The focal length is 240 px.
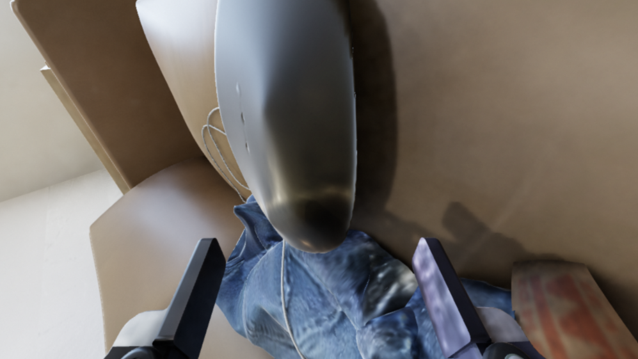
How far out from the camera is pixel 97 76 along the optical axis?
667mm

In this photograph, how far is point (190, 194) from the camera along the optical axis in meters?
0.713

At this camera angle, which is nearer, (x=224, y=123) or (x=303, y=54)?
(x=303, y=54)

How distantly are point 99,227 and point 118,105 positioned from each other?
1.292 ft

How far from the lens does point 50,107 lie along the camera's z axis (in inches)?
42.89

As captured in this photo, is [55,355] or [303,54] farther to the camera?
[55,355]

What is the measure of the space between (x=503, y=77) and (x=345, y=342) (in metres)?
0.238

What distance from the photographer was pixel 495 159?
0.127 metres

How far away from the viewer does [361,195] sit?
20.8 centimetres

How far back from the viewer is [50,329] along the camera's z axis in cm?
63.8

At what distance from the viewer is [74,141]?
3.912ft

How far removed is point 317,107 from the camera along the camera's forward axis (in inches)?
5.18

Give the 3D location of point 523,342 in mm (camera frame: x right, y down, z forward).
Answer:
(61, 48, 71)

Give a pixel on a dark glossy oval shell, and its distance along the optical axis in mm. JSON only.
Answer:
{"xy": [259, 52], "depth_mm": 161}

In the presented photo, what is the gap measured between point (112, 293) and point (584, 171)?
2.701 ft

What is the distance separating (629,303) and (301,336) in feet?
0.776

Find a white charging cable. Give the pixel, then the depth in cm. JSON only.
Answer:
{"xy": [284, 308], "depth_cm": 26.7}

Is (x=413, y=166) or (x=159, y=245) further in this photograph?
(x=159, y=245)

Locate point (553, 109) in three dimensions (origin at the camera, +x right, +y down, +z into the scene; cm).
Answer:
(10.5, -3.2, 10.7)
